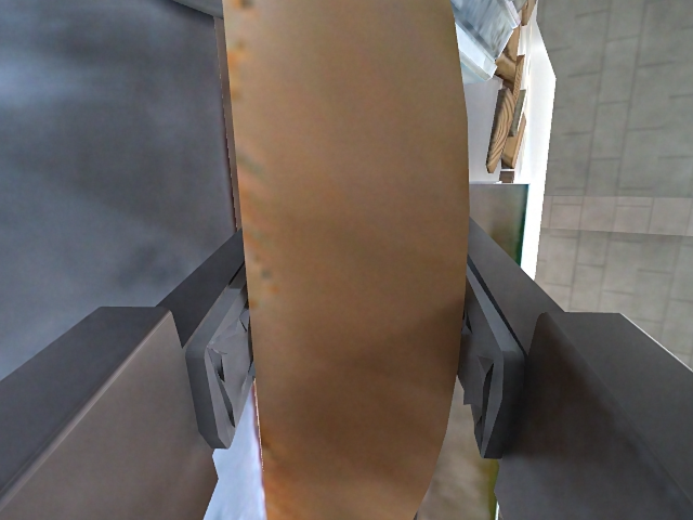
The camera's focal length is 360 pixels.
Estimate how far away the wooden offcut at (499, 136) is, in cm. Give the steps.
Actual size ~ 12.0 cm
Edges: (493, 173), (508, 87)
Size in the image = sqrt((508 - 493)**2 + (173 - 87)**2) = 87 px
Distance from the camera = focal length * actual size / size in the image = 360 * 12.0 / 87 = 49.7 cm
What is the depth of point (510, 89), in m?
0.520
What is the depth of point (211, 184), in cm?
12.8
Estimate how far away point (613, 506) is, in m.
0.022
